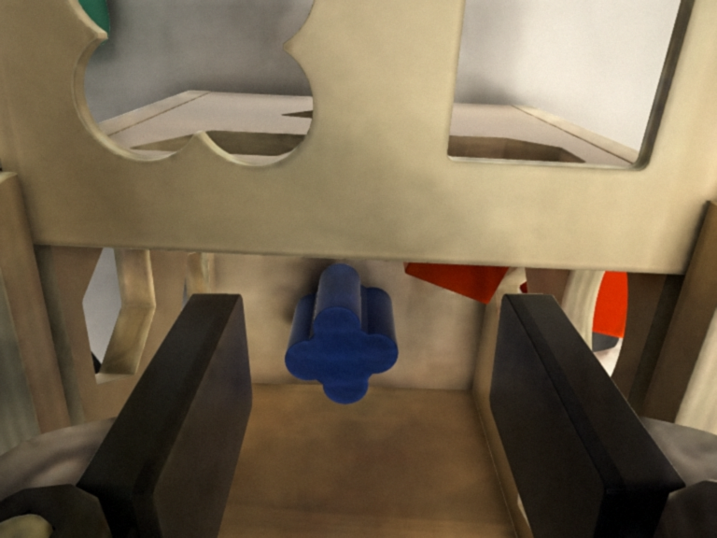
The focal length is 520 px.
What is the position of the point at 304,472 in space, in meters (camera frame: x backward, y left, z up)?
(-0.201, 0.021, -0.078)

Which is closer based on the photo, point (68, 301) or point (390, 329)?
point (68, 301)

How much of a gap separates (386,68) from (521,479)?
0.209ft

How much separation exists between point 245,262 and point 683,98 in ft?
0.57

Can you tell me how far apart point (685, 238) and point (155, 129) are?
12.0 cm

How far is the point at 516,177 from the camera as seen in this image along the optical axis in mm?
91

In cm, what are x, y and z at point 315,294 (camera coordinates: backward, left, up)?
(-22.8, 1.9, -1.1)

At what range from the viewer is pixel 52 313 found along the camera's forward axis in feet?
0.35

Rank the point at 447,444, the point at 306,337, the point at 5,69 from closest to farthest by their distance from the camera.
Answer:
the point at 5,69 < the point at 306,337 < the point at 447,444

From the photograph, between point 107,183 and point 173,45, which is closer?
point 107,183

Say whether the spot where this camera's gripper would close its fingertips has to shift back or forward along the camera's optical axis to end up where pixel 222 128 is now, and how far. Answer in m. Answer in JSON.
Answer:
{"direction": "forward", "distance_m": 0.054}

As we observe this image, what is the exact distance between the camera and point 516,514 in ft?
0.59

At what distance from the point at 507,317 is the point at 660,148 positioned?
0.04 metres

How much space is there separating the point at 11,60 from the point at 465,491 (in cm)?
18.7

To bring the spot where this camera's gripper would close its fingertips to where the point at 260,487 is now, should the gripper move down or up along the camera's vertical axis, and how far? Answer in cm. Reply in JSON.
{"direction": "down", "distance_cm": 6.8}

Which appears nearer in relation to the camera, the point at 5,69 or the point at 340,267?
the point at 5,69

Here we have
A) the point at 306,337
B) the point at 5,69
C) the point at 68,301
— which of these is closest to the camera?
the point at 5,69

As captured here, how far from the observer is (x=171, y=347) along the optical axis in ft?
0.21

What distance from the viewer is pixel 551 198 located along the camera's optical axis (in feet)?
0.30

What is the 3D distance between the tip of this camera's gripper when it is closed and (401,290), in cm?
14.7

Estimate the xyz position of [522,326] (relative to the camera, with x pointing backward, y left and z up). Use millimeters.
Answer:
(-69, -22, -8)

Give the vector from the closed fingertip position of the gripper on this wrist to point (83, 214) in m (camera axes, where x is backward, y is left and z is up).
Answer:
(-0.009, 0.051, 0.022)

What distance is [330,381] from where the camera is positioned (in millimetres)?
201

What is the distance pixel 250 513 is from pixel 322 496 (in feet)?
0.09

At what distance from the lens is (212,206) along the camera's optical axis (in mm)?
93

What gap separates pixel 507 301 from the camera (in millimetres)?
76

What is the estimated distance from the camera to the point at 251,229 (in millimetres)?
94
